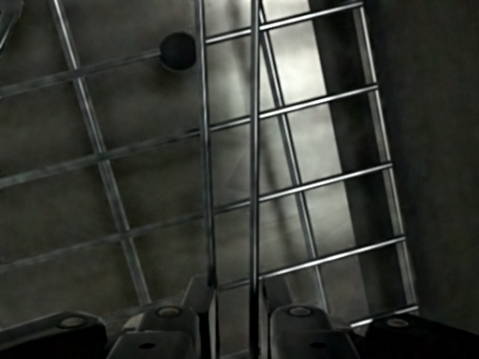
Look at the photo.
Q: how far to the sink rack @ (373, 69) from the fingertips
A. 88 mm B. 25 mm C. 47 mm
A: A. 88 mm
